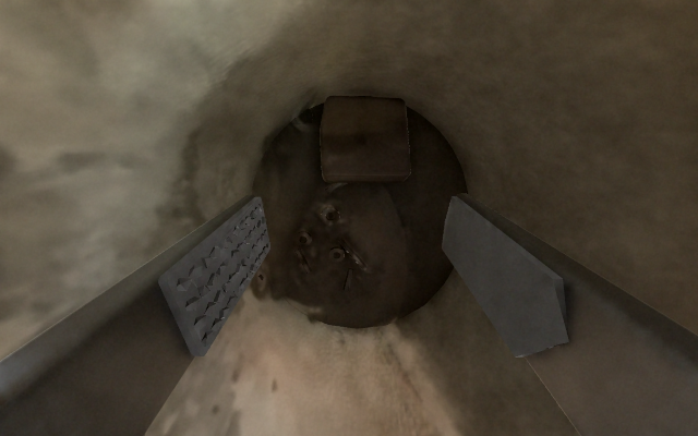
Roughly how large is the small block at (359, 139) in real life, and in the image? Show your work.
Actual size ≈ 6.1 cm
Edges: (319, 139), (408, 139)
Size in the image = 408 - 319 = 89 px
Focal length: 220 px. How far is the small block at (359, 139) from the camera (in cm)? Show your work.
Depth = focal length * actual size / size in the image = 220 * 6.1 / 89 = 15.1 cm
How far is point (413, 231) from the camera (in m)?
0.169
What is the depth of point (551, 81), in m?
0.064
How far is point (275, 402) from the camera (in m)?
0.113
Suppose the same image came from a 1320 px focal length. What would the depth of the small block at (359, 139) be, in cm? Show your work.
Depth = focal length * actual size / size in the image = 1320 * 6.1 / 89 = 90.5 cm
